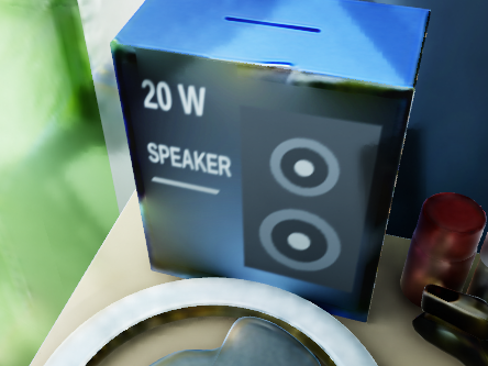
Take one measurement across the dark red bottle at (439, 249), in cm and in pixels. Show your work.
True size ≈ 4.5 cm
Edges: (411, 240), (472, 261)
Size in pixels = √((472 - 411)² + (261 - 240)²) = 65 px
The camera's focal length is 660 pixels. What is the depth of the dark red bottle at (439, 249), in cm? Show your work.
Distance from the camera = focal length · true size / size in pixels = 660 · 4.5 / 65 = 45.7 cm
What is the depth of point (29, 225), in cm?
85.6
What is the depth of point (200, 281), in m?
0.511
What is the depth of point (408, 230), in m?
0.665
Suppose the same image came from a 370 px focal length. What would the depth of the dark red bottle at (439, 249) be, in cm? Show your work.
Distance from the camera = focal length · true size / size in pixels = 370 · 4.5 / 65 = 25.6 cm
